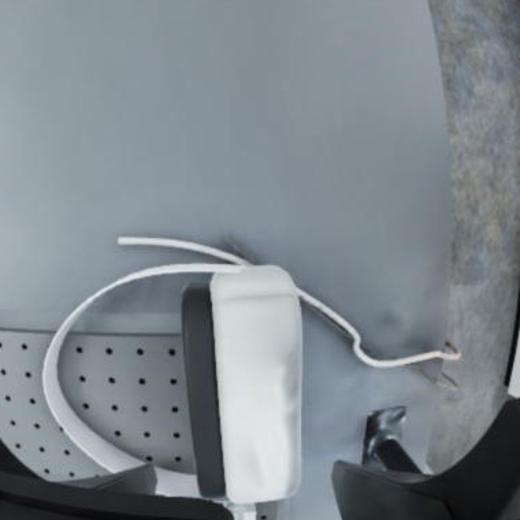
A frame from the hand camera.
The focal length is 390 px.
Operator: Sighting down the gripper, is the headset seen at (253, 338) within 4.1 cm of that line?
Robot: yes
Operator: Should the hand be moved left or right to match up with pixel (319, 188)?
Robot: right
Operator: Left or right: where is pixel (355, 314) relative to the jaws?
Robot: right
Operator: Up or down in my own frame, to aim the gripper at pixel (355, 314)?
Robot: down
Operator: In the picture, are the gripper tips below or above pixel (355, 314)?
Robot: below
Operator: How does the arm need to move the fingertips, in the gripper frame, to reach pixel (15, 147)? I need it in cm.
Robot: 19.2 cm left / 12.3 cm up / 19.4 cm forward
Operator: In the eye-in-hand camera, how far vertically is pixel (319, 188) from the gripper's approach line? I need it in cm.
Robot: 8.3 cm up
